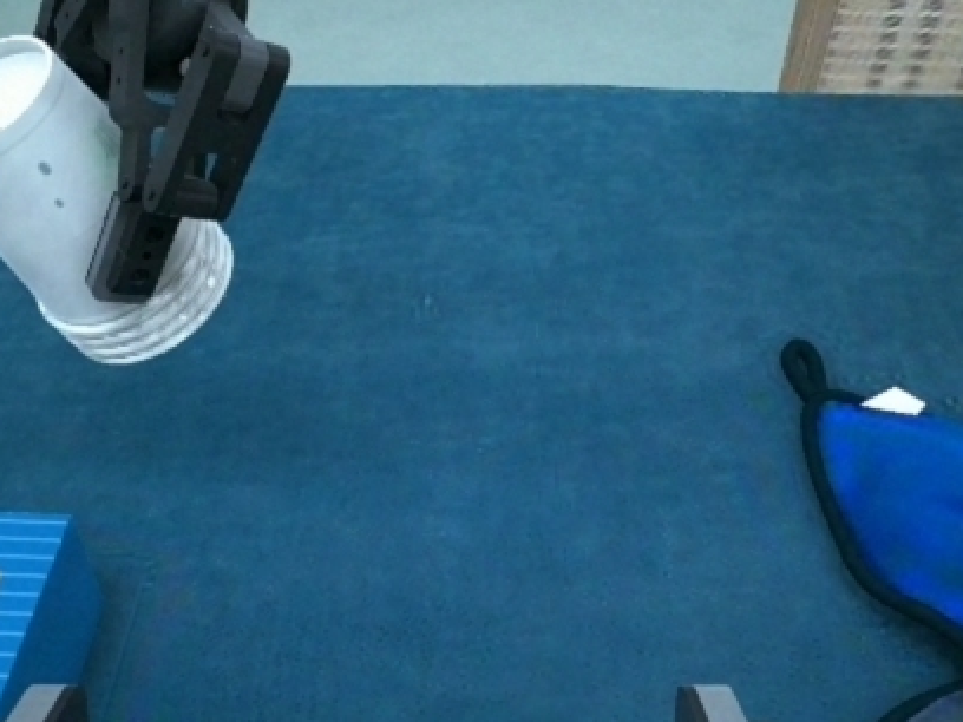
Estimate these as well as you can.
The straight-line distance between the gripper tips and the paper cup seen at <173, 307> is 24.5 cm.
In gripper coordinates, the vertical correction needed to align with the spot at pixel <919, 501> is 8.0 cm down.
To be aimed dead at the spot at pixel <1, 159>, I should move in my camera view up.
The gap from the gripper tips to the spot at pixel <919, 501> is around 36.3 cm.
